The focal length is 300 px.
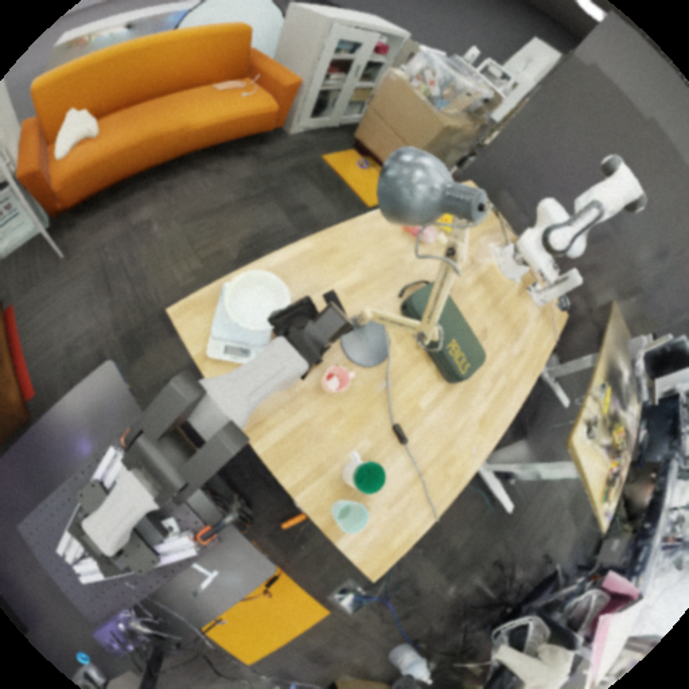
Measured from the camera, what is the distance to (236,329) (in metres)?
0.686

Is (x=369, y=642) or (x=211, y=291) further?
(x=369, y=642)

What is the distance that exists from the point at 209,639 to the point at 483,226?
246.8 cm

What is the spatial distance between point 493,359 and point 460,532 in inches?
48.24

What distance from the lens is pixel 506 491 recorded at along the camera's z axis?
5.517 ft

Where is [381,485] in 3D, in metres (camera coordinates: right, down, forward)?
(0.084, 0.318, 0.622)

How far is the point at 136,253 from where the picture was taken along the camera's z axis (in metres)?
1.339

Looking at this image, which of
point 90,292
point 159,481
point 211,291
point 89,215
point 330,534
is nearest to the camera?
point 159,481

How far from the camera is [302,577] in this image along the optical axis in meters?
1.149

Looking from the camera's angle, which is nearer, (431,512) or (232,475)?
(431,512)

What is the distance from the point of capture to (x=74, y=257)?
1187 millimetres

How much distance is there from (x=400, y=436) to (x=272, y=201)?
5.377 feet

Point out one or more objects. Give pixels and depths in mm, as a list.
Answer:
- white bowl (241, 303): 703 mm
- desk lamp (428, 193): 415 mm
- white mug (366, 481): 688 mm
- turquoise cup (355, 512): 648 mm
- pink cup (337, 380): 745 mm

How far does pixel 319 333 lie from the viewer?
0.490 metres

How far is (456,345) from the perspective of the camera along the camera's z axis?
835 mm

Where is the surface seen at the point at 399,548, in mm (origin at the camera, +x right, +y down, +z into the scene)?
(148, 555, 673)

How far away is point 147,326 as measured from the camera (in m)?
1.269

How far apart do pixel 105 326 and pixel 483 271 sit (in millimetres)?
1803
